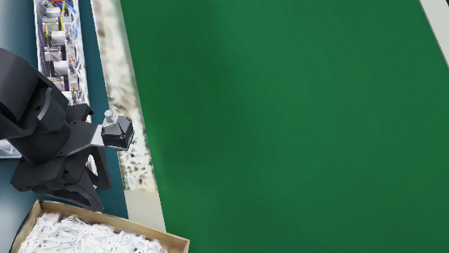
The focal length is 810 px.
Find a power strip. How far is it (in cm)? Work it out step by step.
Location: (69, 68)
Edge pixels: (34, 12), (79, 7)
Size in pixels = sqrt((79 - 34)^2 + (12 - 7)^2) = 45 px
Actual size ≈ 6.2 cm
Distance = focal length * actual size / size in pixels = 810 * 6.2 / 45 = 111.6 cm
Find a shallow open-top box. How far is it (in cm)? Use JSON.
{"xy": [52, 207], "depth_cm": 95.8}
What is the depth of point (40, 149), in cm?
81.8
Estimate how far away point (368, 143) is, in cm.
110.9
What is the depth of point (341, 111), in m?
1.132
